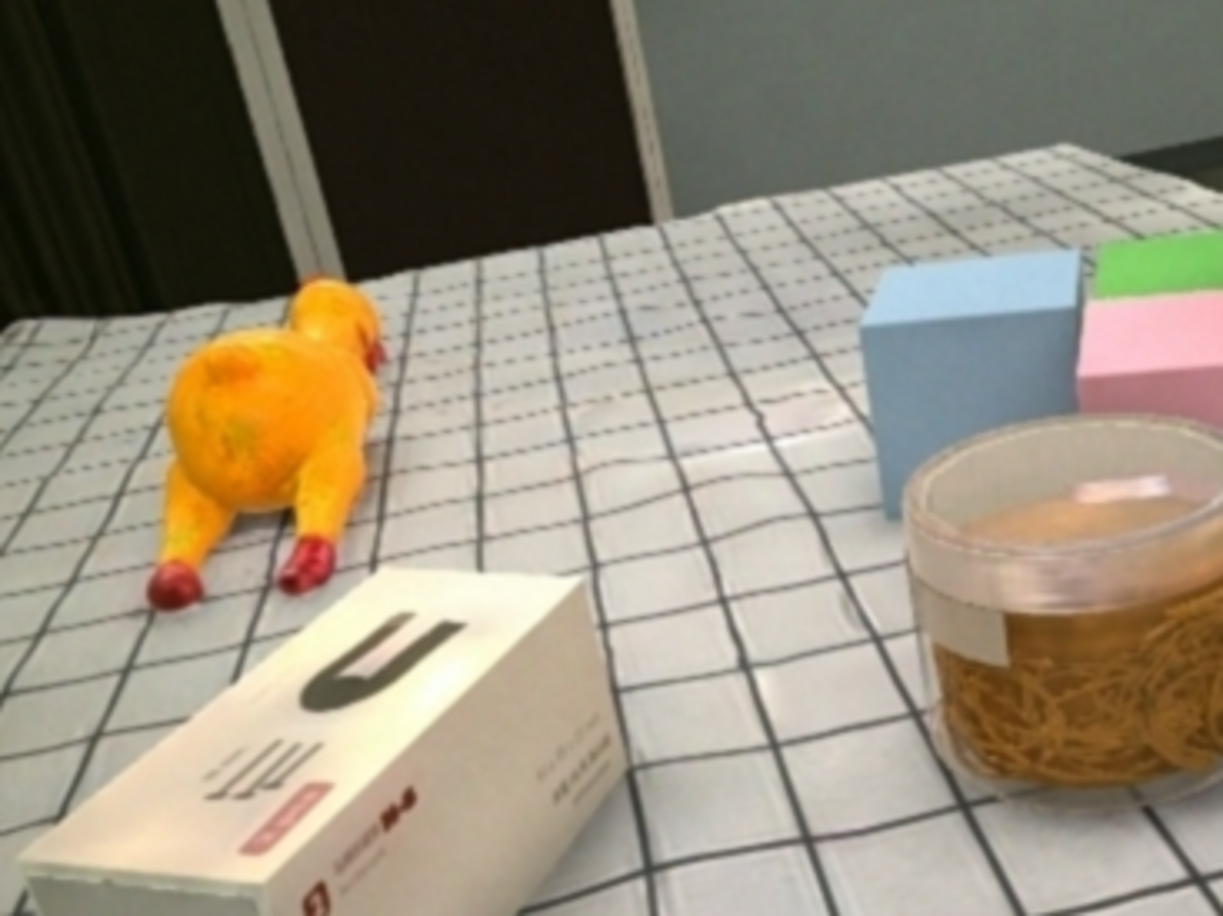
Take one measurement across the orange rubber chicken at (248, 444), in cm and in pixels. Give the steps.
Physical size: about 7.1 cm
Edges: (170, 436), (362, 457)
Size in the image = sqrt((362 - 170)^2 + (457 - 436)^2) = 193 px
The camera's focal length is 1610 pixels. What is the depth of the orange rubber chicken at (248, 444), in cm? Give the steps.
Depth = focal length * physical size / size in the image = 1610 * 7.1 / 193 = 59.2 cm
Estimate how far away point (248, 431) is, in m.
0.61
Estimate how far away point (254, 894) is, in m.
0.29
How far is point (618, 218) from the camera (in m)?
1.73
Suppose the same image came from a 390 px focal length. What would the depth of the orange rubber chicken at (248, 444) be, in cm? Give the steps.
Depth = focal length * physical size / size in the image = 390 * 7.1 / 193 = 14.3 cm
